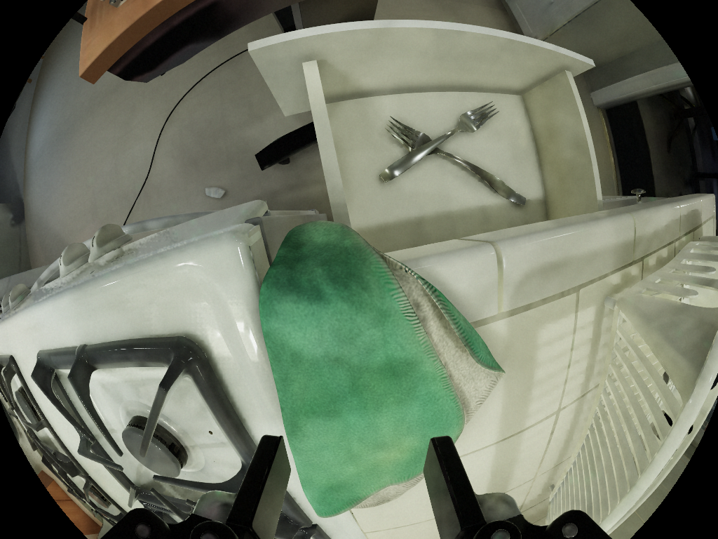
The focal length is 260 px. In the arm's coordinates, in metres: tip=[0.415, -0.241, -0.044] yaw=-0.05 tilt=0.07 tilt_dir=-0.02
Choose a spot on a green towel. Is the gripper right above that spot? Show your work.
Green towel: at (410, 375)
Where the gripper would land: (351, 388)
Gap right in the picture ≈ 0.030 m
Gap up in the picture ≈ 0.003 m
Picture right, in the arm's axes = (cos(yaw), sin(yaw)) = (cos(-0.05), sin(-0.05)) = (0.999, -0.050)
Picture up, in the arm's axes = (-sin(yaw), cos(yaw)) = (0.050, 0.999)
Move = gap right × picture right + gap up × picture up = 0.030 × (0.999, -0.050) + 0.003 × (0.050, 0.999) = (0.030, 0.001) m
New position = tip + move = (0.415, -0.241) + (0.030, 0.001) = (0.445, -0.240) m
Distance to move = √(0.030² + 0.001²) = 0.030 m
Lined up (within 0.02 m)? 0.030 ≥ 0.02, so no
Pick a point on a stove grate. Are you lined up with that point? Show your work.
Stove grate: at (139, 354)
Where the gripper would land: (351, 388)
Gap right in the picture ≈ -0.131 m
Gap up in the picture ≈ 0.004 m
Picture right, in the arm's axes = (cos(yaw), sin(yaw)) = (cos(-0.05), sin(-0.05)) = (0.999, -0.050)
Picture up, in the arm's axes = (-sin(yaw), cos(yaw)) = (0.050, 0.999)
Move = gap right × picture right + gap up × picture up = -0.131 × (0.999, -0.050) + 0.004 × (0.050, 0.999) = (-0.131, 0.011) m
New position = tip + move = (0.415, -0.241) + (-0.131, 0.011) = (0.284, -0.230) m
Distance to move = √((-0.131)² + 0.011²) = 0.131 m
Lined up (within 0.02 m)? 0.131 ≥ 0.02, so no
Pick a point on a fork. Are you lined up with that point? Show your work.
Fork: at (398, 168)
Where the gripper would land: (351, 388)
Gap right in the picture ≈ 0.060 m
Gap up in the picture ≈ 0.138 m
Picture right, in the arm's axes = (cos(yaw), sin(yaw)) = (cos(-0.05), sin(-0.05)) = (0.999, -0.050)
Picture up, in the arm's axes = (-sin(yaw), cos(yaw)) = (0.050, 0.999)
Move = gap right × picture right + gap up × picture up = 0.060 × (0.999, -0.050) + 0.138 × (0.050, 0.999) = (0.067, 0.135) m
New position = tip + move = (0.415, -0.241) + (0.067, 0.135) = (0.482, -0.106) m
Distance to move = √(0.067² + 0.135²) = 0.151 m
Lined up (within 0.02 m)? 0.151 ≥ 0.02, so no
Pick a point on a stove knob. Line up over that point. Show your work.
Stove knob: at (77, 257)
Where the gripper would land: (351, 388)
Gap right in the picture ≈ -0.294 m
Gap up in the picture ≈ 0.059 m
Picture right, in the arm's axes = (cos(yaw), sin(yaw)) = (cos(-0.05), sin(-0.05)) = (0.999, -0.050)
Picture up, in the arm's axes = (-sin(yaw), cos(yaw)) = (0.050, 0.999)
Move = gap right × picture right + gap up × picture up = -0.294 × (0.999, -0.050) + 0.059 × (0.050, 0.999) = (-0.291, 0.074) m
New position = tip + move = (0.415, -0.241) + (-0.291, 0.074) = (0.124, -0.167) m
Distance to move = √((-0.291)² + 0.074²) = 0.300 m
Lined up before moving (within 0.02 m)? 0.300 ≥ 0.02, so no
